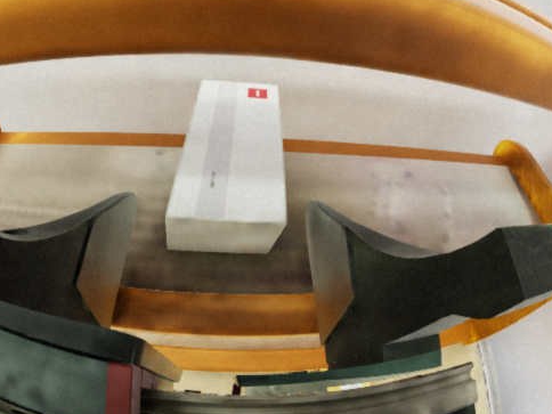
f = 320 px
> Can you tell me which is farther away, the white cardboard box at <210, 199> or pixel <16, 379>?
The white cardboard box at <210, 199>.
> Given pixel <152, 79> and pixel <105, 222>, return the one farther from the camera.
Pixel <152, 79>.
> Which is the closer of the two, pixel <395, 224> or pixel <140, 105>?
Pixel <395, 224>.
> Let me know the depth of pixel <218, 66>. [m]
0.237m.
> Length of the straight line joining pixel <105, 222> and the white cardboard box at <210, 199>, in m?
0.047m.
